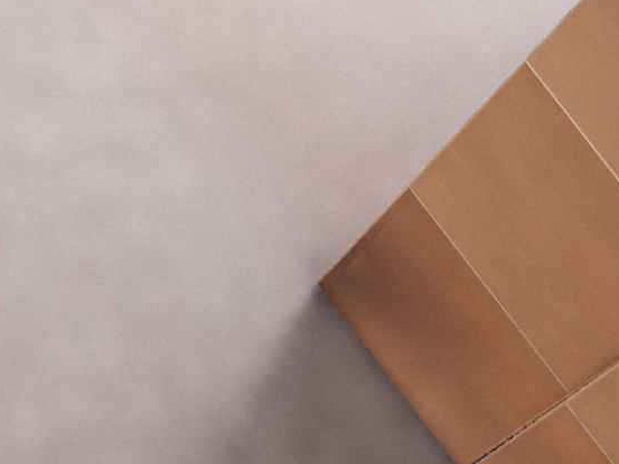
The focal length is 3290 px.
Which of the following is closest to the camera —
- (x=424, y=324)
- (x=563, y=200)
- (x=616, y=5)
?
(x=616, y=5)

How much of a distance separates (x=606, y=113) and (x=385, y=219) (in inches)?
11.17

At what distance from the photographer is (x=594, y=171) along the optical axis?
1336 millimetres

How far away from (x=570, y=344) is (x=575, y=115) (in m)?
0.179

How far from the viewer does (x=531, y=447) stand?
157.9 cm

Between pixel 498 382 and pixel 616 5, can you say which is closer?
pixel 616 5

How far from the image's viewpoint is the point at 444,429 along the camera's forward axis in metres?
1.674

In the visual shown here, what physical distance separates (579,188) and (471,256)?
151 mm

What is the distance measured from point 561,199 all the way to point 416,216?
0.157 m

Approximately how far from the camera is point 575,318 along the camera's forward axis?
4.738ft

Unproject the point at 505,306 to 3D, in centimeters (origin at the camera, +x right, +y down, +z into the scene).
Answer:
(9.0, 3.4, 150.5)

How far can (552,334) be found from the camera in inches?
58.20

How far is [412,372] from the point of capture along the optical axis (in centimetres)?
166.2

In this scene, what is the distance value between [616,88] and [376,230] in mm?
325

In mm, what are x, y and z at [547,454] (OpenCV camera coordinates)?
(113, 106, 1565)

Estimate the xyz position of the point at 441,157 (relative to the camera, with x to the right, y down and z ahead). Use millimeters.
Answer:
(59, -33, 1459)

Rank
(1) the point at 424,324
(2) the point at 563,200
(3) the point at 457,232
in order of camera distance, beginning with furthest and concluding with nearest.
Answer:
1. (1) the point at 424,324
2. (3) the point at 457,232
3. (2) the point at 563,200

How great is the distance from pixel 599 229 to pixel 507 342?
173 mm

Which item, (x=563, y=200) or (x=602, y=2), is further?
(x=563, y=200)

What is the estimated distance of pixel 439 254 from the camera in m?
1.533

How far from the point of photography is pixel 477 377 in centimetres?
158.9

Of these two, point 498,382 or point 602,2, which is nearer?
point 602,2

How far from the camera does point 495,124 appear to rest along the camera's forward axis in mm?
1389
